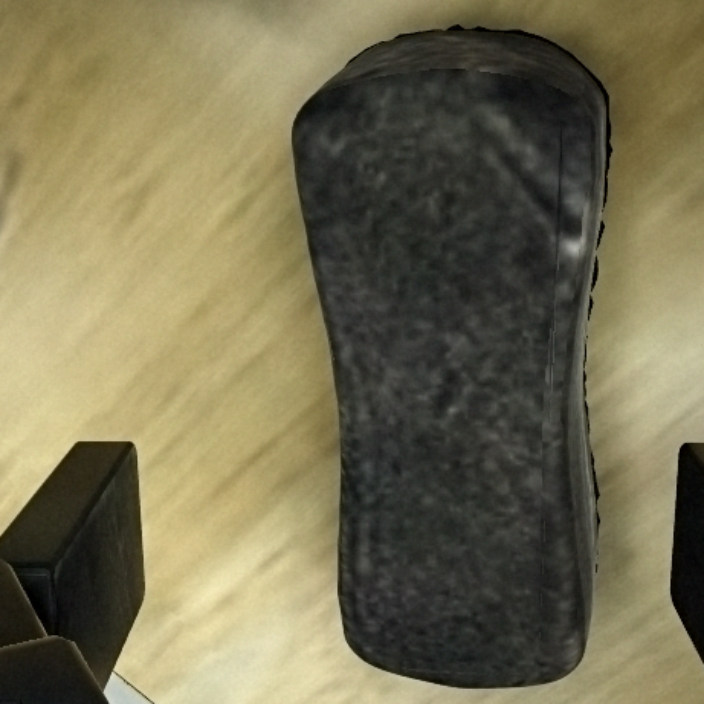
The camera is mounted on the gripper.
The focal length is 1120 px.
**Question:** Say the depth of point x=680, y=168.
**Answer:** 20.4 centimeters

**Question:** Distance from camera to the black block at x=469, y=439: does it exceed 33 centimeters?
**Answer:** No

**Question:** Need depth of point x=125, y=135 from the camera.
**Answer:** 22.5 centimeters

**Question:** Point x=547, y=541 is how far from the camera?
**Answer:** 20.8 centimeters

**Question:** What's the length of the vector from the black block at x=469, y=439 to point x=547, y=541?
**Answer:** 2.5 centimeters

**Question:** How much farther into the scene does point x=449, y=632 lie than point x=2, y=564?
**Answer:** 12.8 centimeters

**Question:** Camera-to-point x=225, y=118 range?
**Answer:** 21.9 centimeters

**Question:** Please tell me the depth of point x=510, y=3 as seen from the camera.
**Answer:** 19.8 centimeters

